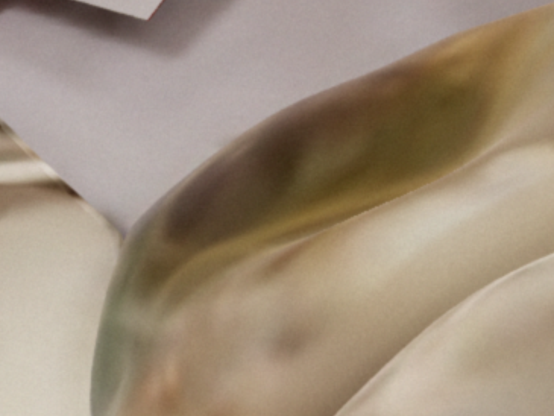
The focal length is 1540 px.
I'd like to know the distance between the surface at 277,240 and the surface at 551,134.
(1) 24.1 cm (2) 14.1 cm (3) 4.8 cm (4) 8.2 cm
3

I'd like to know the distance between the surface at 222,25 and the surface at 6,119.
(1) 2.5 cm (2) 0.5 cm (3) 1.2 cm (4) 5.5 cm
4

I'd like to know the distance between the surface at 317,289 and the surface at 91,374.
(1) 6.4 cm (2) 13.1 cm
1

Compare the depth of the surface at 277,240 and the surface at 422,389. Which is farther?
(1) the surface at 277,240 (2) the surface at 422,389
1

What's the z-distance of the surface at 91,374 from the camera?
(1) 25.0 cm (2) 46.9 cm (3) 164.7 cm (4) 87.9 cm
1

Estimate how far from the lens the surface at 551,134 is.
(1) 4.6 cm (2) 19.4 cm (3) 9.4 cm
2

